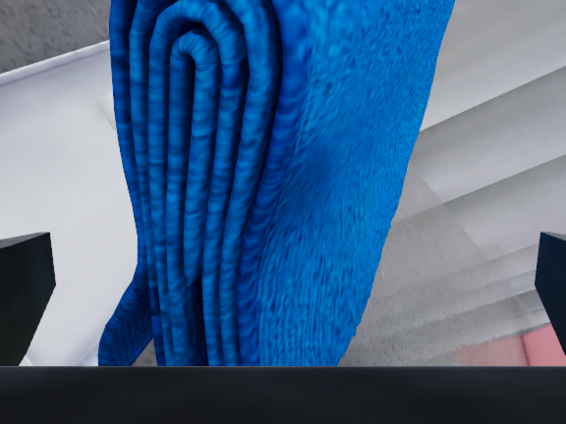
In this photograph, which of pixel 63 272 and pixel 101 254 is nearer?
pixel 63 272

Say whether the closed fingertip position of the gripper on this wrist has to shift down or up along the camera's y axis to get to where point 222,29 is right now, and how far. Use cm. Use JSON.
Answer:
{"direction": "up", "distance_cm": 3.4}

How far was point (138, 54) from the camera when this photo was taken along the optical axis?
0.305 ft

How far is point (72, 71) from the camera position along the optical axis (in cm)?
28.5

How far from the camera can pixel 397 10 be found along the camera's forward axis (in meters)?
0.111

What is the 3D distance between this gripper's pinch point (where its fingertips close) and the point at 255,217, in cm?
2.1

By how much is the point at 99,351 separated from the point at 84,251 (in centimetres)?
11.9

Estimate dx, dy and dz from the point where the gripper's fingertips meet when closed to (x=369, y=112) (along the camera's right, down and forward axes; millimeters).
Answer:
(15, -29, 10)

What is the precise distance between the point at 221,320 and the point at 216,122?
34 mm

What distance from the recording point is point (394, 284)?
0.558 metres

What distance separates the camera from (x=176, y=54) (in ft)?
0.289

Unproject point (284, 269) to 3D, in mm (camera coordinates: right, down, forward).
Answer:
(0, 10, 114)

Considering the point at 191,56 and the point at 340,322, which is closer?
the point at 191,56

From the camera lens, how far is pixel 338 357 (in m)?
0.149

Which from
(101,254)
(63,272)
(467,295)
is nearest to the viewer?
(63,272)

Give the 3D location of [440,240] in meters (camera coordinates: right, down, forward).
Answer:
(0.189, 0.035, 0.763)

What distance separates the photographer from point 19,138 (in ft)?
0.797

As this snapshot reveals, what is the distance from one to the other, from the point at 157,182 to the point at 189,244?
1.1cm

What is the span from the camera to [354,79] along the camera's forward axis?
0.103 meters

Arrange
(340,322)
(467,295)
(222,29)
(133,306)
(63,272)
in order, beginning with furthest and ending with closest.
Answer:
(467,295) → (63,272) → (340,322) → (133,306) → (222,29)

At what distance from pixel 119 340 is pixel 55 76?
6.63 inches

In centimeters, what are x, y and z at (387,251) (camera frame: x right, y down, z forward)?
(9.5, 3.6, 57.6)

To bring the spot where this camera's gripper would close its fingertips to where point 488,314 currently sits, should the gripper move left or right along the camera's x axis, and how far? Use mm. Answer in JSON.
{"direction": "right", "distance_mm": 269}

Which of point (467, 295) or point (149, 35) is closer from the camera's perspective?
point (149, 35)

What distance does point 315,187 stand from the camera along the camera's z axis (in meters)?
0.113

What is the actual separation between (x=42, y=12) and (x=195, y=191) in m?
0.230
